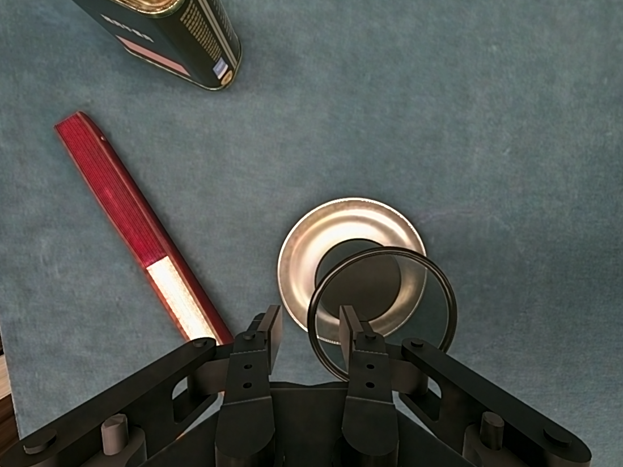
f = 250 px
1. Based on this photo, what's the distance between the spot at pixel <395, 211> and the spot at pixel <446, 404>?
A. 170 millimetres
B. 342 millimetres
A.
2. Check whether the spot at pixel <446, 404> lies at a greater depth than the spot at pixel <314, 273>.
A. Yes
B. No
B.
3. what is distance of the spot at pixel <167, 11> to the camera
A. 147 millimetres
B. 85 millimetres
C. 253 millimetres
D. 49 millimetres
A.
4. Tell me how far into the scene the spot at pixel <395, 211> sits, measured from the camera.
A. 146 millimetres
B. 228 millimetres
B.
